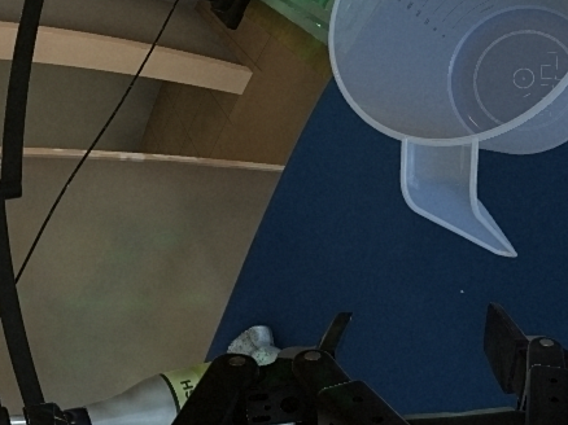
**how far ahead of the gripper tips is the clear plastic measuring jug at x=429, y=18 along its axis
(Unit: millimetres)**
About 105 millimetres.

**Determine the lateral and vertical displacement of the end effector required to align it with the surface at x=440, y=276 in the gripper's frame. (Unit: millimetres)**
You'd move 42 millimetres to the right and 21 millimetres down.

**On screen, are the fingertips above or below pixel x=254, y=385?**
In the picture, the fingertips are above pixel x=254, y=385.

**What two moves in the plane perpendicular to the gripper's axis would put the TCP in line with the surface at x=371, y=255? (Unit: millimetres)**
The alignment correction needed for the surface at x=371, y=255 in gripper coordinates is 5 millimetres to the left and 18 millimetres down.

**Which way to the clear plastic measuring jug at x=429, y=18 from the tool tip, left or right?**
Right, as far as I can tell.

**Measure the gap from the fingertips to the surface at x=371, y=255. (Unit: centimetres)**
That's about 16.6 centimetres.

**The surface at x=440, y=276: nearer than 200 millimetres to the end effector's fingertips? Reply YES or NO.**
YES

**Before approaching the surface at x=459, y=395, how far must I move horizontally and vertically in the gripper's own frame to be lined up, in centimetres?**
The alignment correction needed for the surface at x=459, y=395 in the gripper frame is 5.9 centimetres to the right and 10.5 centimetres down.

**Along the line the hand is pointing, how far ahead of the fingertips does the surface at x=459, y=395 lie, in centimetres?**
9.1 centimetres.

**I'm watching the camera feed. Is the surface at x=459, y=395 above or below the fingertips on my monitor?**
In the picture, the surface at x=459, y=395 is below the fingertips.

